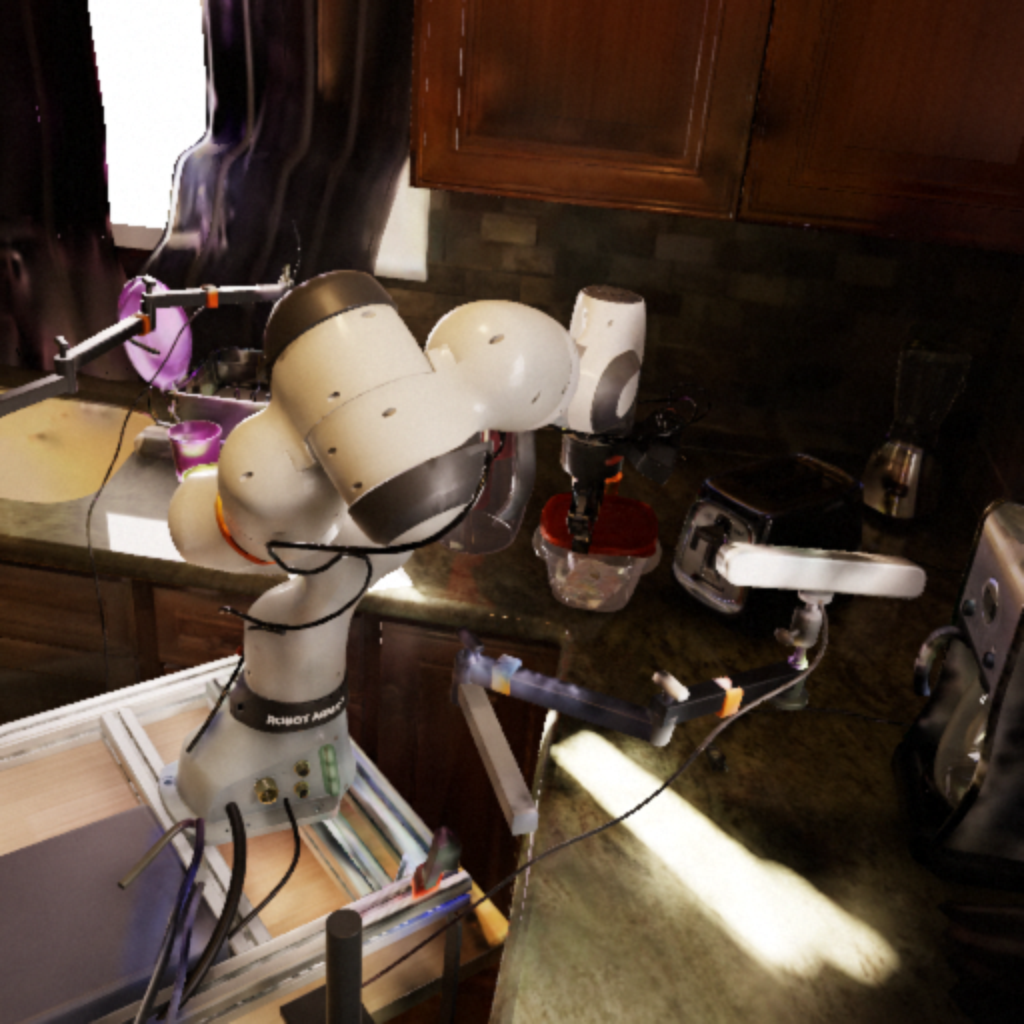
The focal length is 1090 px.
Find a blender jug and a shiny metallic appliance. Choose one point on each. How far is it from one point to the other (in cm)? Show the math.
Blender jug: pixel (931, 399), depth ≈ 171.6 cm
Shiny metallic appliance: pixel (901, 455), depth ≈ 177.1 cm
Gap in the image plane ≈ 8.9 cm
Depth gap = 177.1 − 171.6 = 5.5 cm
Straight-line distance = √(gap in the image plane² + depth gap²) = √(8.9² + 5.5²) = 10.5 cm
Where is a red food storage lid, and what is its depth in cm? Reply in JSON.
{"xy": [637, 533], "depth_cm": 146.6}
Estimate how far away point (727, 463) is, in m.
1.98
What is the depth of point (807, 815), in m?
1.19
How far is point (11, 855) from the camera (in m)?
1.12
